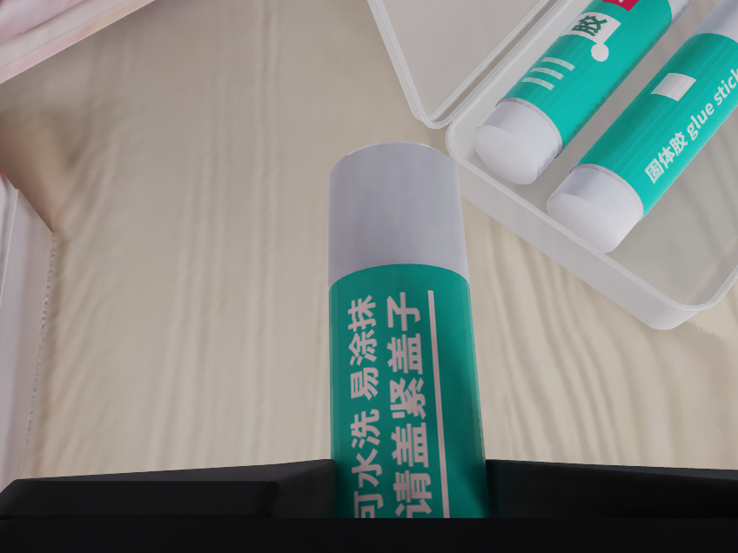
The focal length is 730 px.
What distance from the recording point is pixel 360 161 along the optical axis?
12.9 centimetres

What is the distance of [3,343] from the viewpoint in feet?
0.660

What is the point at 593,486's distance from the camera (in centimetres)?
7.1

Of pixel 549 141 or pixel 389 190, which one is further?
pixel 549 141

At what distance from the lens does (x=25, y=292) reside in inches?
8.48

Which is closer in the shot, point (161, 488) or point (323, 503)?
point (161, 488)

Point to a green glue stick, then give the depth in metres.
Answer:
[373,225], 0.122 metres

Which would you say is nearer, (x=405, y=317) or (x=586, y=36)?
(x=405, y=317)

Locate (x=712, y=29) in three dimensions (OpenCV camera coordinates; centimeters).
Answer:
(10.4, -7.5, 22.7)

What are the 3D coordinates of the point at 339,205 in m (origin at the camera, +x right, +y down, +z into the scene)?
(-0.005, -0.013, 0.129)

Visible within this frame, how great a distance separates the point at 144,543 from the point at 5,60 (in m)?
0.248

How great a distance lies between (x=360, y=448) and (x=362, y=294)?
0.025 m

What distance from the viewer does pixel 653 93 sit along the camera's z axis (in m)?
0.220

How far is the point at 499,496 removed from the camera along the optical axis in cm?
10.5

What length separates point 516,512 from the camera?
9.6 centimetres

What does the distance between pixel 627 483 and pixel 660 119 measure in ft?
0.569

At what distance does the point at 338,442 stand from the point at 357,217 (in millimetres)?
38

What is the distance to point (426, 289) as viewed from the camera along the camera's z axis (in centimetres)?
11.8
